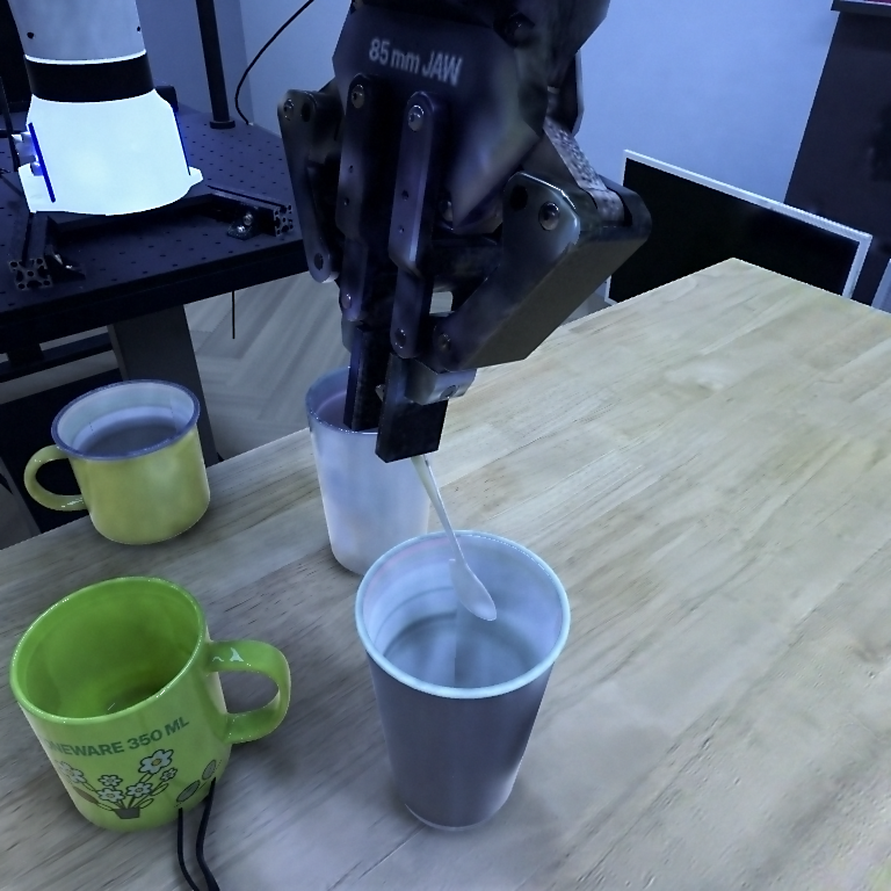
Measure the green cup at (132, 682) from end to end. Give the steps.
True size: about 12.2 cm
Opposite edges: (55, 603), (221, 774)
Apparent size = sqrt((221 - 55)^2 + (774 - 603)^2) = 238 px
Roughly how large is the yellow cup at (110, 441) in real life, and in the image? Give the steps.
True size: about 11.6 cm
Opposite edges: (104, 385), (123, 542)
Apparent size = sqrt((123 - 104)^2 + (542 - 385)^2) = 158 px
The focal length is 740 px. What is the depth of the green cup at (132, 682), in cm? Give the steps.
Depth = focal length * true size / apparent size = 740 * 12.2 / 238 = 37.9 cm
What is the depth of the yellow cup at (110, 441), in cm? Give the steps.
Depth = focal length * true size / apparent size = 740 * 11.6 / 158 = 54.3 cm
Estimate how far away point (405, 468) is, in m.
0.45
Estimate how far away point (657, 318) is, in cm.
84.5
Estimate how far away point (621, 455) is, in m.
0.63
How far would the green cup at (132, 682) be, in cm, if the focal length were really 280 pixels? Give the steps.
Depth = focal length * true size / apparent size = 280 * 12.2 / 238 = 14.4 cm
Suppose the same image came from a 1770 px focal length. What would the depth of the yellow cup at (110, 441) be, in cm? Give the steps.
Depth = focal length * true size / apparent size = 1770 * 11.6 / 158 = 129.9 cm
